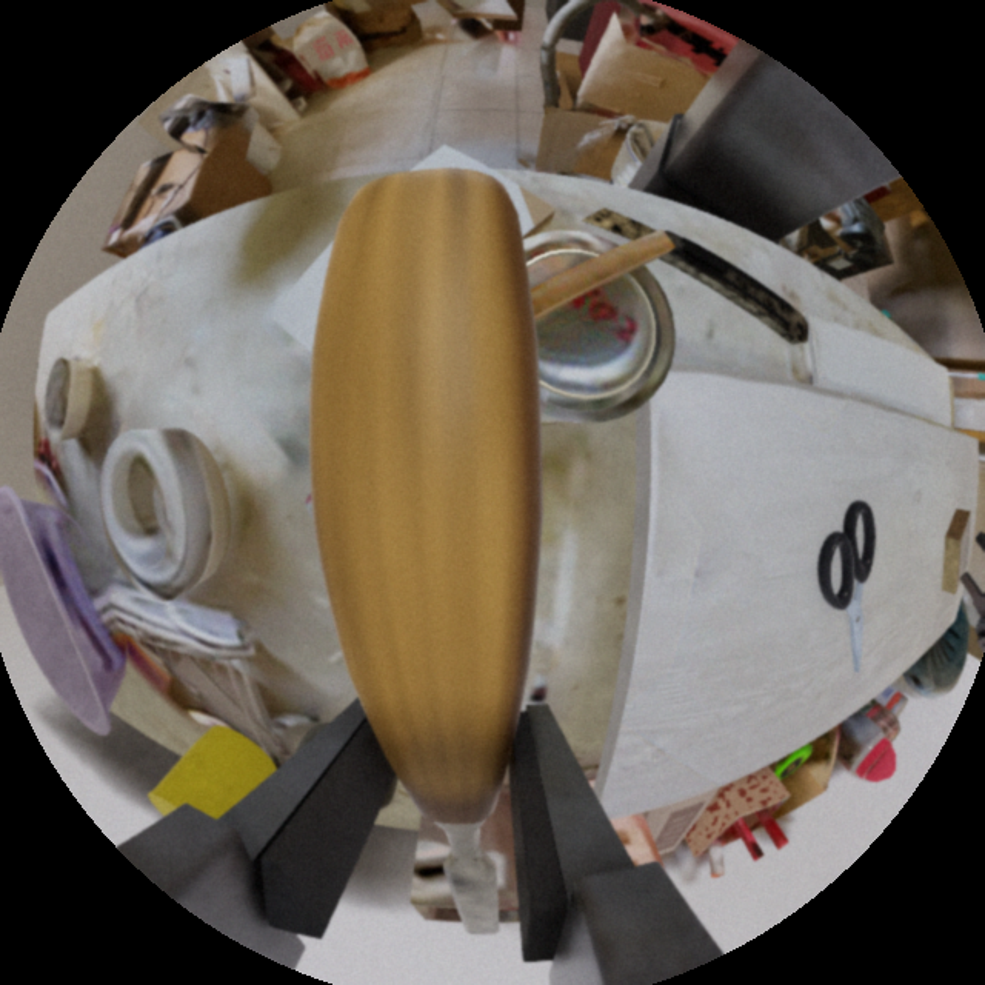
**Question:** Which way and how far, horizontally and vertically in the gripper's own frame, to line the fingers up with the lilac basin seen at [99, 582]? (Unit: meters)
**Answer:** left: 0.379m, then down: 0.024m

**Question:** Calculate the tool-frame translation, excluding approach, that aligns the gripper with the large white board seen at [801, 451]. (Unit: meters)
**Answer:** right: 0.195m, then up: 0.084m

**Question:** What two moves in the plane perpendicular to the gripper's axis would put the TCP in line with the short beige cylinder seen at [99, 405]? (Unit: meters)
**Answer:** left: 0.354m, then up: 0.141m

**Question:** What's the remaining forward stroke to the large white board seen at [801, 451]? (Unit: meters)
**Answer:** 0.094m

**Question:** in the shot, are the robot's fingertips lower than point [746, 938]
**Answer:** no

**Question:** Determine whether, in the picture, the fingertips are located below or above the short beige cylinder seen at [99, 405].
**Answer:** below

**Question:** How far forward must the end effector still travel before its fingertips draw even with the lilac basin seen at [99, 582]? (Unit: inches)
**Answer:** 5.4in

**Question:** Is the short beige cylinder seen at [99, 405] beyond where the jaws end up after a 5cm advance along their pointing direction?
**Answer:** yes

